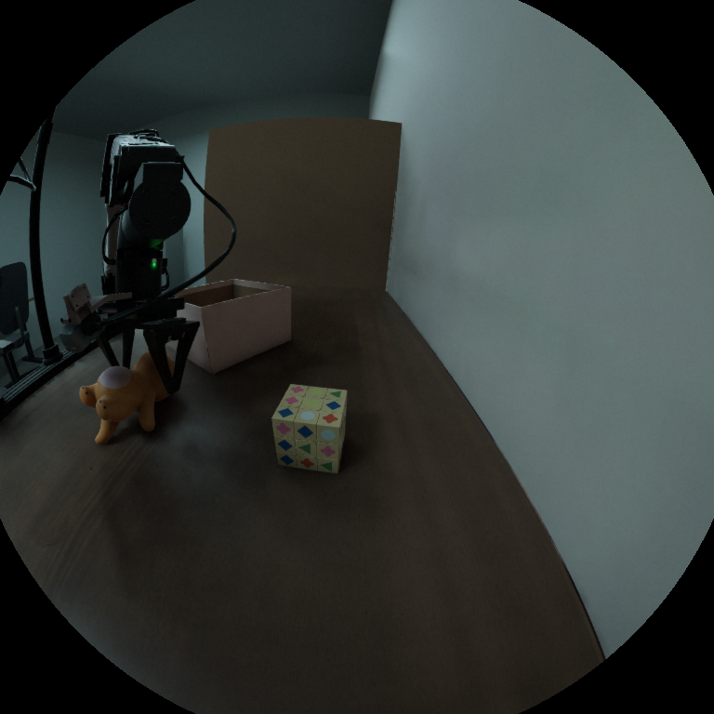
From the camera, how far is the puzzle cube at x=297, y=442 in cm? 21.4
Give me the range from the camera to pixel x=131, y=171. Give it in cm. 15.8
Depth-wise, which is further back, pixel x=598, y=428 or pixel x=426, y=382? pixel x=426, y=382
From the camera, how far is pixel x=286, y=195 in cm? 87.6
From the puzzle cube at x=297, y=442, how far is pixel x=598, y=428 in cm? 23.6
